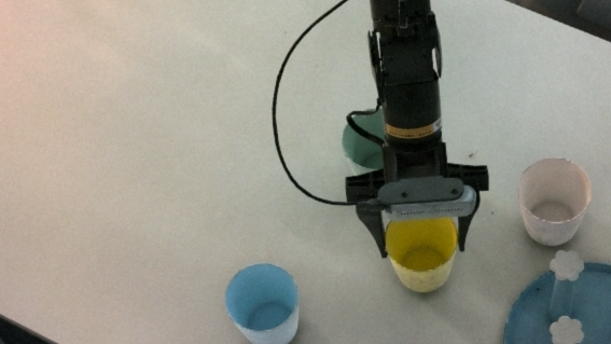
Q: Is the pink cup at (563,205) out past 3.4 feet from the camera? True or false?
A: True.
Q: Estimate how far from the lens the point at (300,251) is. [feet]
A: 5.2
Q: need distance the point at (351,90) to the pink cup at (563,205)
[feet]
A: 0.9
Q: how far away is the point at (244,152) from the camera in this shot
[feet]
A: 5.4
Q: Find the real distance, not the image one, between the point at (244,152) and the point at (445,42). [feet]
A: 0.9
